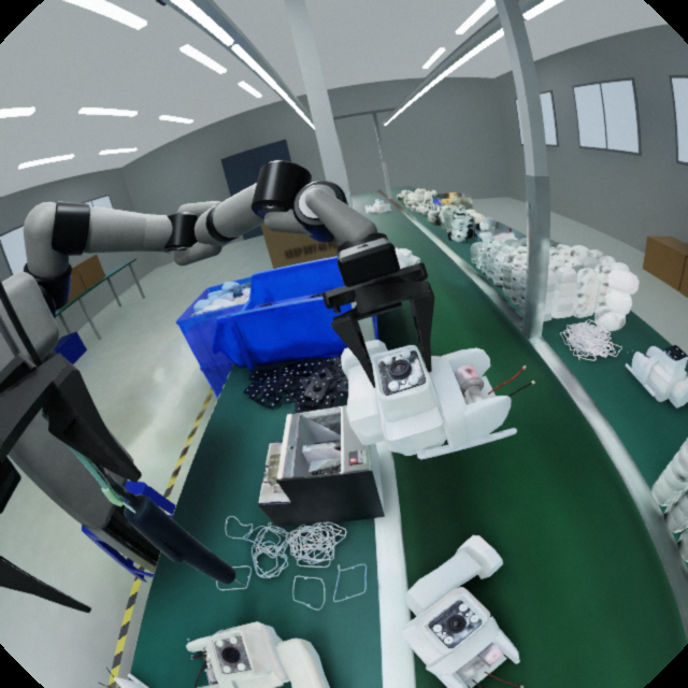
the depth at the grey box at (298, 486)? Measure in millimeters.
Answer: 391
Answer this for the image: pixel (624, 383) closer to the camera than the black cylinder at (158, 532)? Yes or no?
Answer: No
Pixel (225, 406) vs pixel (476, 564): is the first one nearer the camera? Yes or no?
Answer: No
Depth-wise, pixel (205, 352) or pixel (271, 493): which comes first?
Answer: pixel (271, 493)
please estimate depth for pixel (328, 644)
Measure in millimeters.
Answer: 287
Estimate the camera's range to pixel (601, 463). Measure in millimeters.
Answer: 405
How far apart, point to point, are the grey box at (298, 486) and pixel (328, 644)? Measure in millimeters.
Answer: 242
